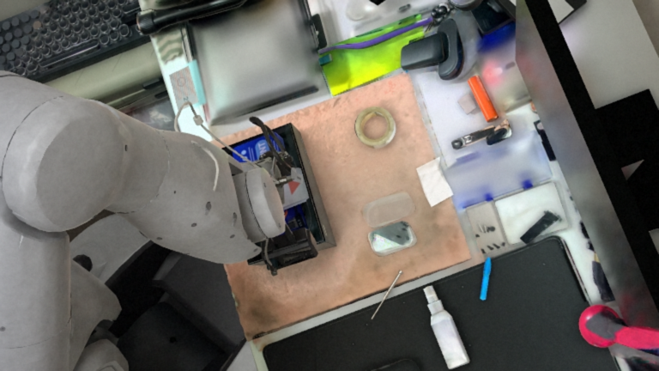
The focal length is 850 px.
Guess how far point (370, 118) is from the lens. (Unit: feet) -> 4.0 feet.
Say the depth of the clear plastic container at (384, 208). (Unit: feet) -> 4.0 feet.
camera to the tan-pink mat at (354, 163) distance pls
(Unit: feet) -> 4.0 feet.
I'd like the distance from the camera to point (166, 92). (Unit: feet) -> 5.1 feet.
